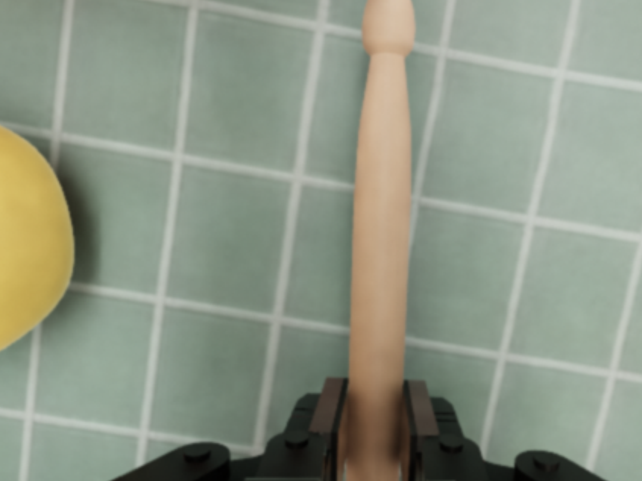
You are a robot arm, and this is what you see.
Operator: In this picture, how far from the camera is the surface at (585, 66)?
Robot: 15.7 cm
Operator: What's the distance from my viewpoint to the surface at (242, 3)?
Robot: 16.7 cm
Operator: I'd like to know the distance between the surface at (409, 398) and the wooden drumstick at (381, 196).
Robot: 5.3 cm
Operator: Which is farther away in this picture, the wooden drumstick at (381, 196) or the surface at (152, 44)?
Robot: the surface at (152, 44)
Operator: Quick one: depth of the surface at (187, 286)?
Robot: 18.1 cm
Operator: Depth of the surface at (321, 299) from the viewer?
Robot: 17.6 cm
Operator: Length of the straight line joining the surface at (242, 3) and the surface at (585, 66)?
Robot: 11.2 cm
